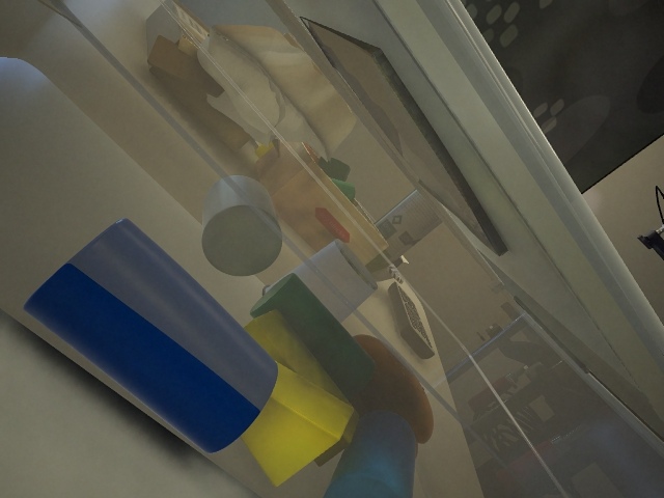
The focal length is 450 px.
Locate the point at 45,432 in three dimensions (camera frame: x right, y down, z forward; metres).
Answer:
(-0.062, 0.039, 0.096)

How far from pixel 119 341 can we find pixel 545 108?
6.37 inches

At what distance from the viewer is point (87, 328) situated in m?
0.102

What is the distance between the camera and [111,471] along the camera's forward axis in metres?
0.103

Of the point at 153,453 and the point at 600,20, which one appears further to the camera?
the point at 600,20

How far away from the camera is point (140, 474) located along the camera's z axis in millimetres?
109

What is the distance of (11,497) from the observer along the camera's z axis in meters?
0.083

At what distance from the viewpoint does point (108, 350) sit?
4.09 inches

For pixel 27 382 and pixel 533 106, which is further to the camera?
pixel 533 106

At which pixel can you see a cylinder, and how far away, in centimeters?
(192,416), 11.1 centimeters

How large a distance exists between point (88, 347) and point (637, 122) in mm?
214

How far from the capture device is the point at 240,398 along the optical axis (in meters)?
0.114

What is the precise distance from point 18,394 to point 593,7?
20.1 centimetres

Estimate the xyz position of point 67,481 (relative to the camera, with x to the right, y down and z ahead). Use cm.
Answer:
(-5.5, 4.8, 9.3)

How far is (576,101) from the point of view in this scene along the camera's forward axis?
0.559 feet

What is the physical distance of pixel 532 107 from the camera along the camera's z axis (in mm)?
165

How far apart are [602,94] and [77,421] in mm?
203

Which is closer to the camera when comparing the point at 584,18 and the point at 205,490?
the point at 205,490
